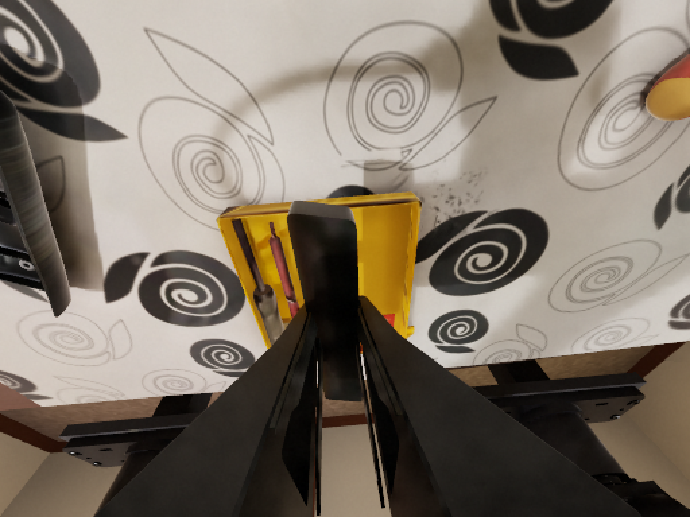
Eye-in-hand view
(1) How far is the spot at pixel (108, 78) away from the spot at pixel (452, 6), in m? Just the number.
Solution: 0.138
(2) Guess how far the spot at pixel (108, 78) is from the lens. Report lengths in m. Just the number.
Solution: 0.094
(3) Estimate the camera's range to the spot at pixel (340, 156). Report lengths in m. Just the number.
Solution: 0.115
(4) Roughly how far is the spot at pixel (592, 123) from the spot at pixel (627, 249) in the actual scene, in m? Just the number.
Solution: 0.103
